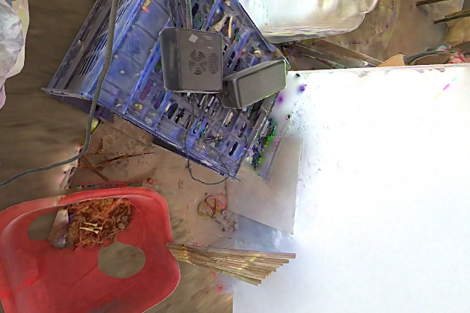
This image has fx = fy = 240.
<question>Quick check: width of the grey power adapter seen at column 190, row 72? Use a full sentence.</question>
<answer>Measured across, the grey power adapter seen at column 190, row 72 comes to 8.4cm.</answer>
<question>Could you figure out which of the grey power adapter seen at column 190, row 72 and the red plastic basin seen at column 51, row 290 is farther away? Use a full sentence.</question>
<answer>Of the grey power adapter seen at column 190, row 72 and the red plastic basin seen at column 51, row 290, the one sitting further away is the red plastic basin.</answer>
